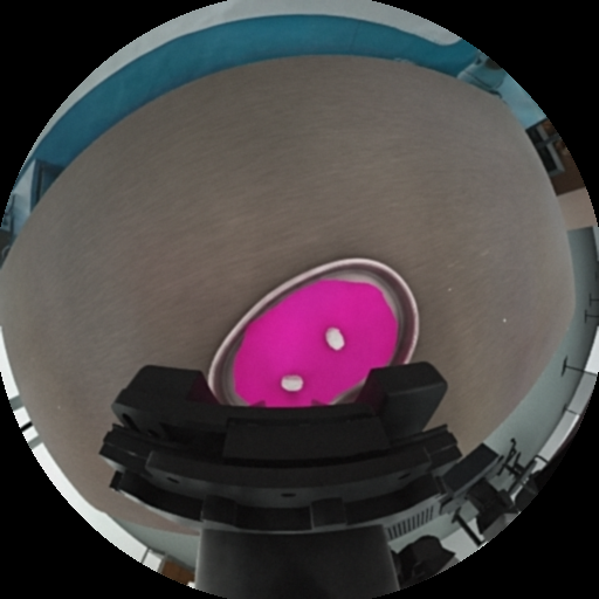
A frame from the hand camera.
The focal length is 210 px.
Q: Between the kidney shaped tray seen at 397,300 and the spot at pixel 131,171, what's the distance in inches? Answer in JSON.
A: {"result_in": 12.8}
Q: Work out how far the spot at pixel 287,214 is from the spot at pixel 249,157. Answer in inches. Answer in JSON.
A: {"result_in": 3.0}
Q: The spot at pixel 287,214 vs the spot at pixel 273,491, which is nearer the lens? Answer in JSON.
A: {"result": "spot at pixel 273,491"}
Q: What's the z-distance of the kidney shaped tray seen at 397,300 from the camera in inches? Answer in JSON.
A: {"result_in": 7.2}
Q: How far is the spot at pixel 279,123 from the spot at pixel 243,166 in inches? Answer in JSON.
A: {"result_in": 2.7}
